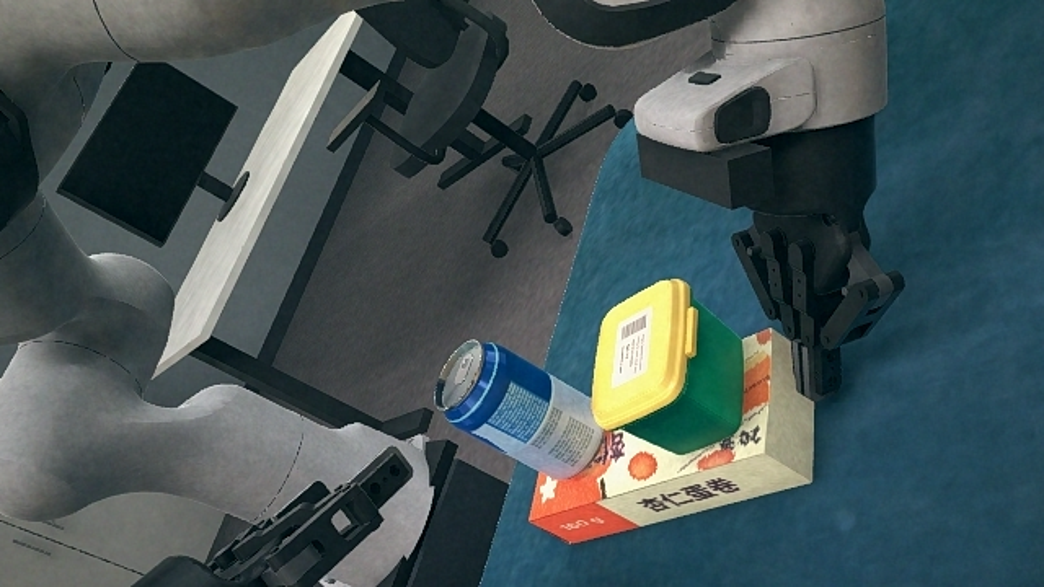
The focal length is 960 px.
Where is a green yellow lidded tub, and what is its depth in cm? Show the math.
Position in the image: (661, 370)
Edge pixels: (667, 280), (667, 451)
Apparent size = 451 - 280 = 171 px
Actual size ≈ 10.6 cm
Depth = focal length × actual size / apparent size = 960 × 10.6 / 171 = 59.5 cm
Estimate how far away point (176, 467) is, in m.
0.826
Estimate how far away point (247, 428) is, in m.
0.859
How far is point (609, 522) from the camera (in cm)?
67.9
